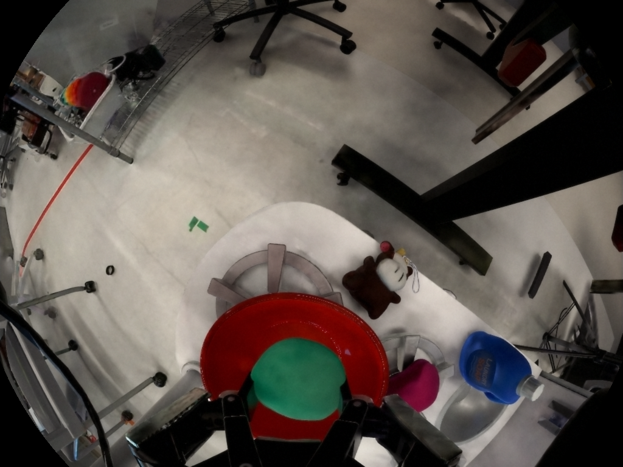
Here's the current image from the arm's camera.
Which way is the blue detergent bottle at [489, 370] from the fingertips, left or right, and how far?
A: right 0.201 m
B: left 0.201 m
A
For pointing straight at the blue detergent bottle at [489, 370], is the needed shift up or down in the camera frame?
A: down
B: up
A
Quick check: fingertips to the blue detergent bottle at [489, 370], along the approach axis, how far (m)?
0.020 m
